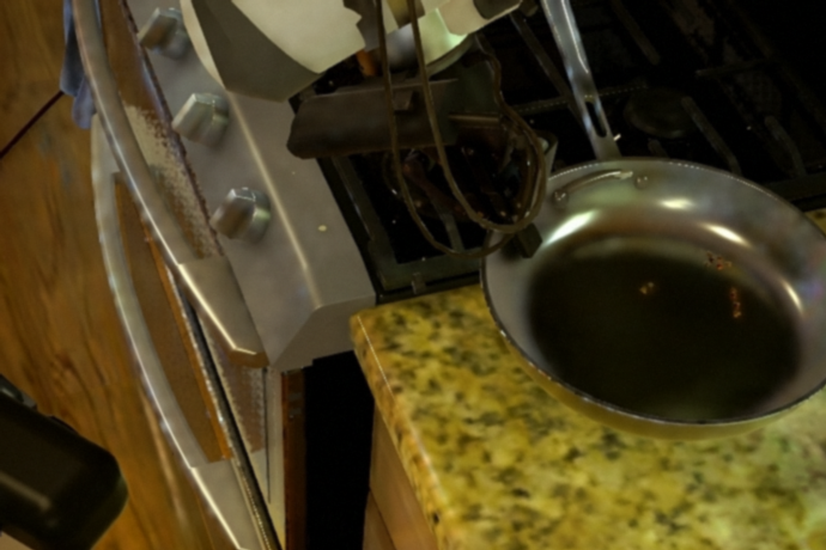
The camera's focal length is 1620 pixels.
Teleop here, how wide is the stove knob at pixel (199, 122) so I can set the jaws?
0.04 metres
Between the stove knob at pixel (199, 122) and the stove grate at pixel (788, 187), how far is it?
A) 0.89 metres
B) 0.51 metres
B
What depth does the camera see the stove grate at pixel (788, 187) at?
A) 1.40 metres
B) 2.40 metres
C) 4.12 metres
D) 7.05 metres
A
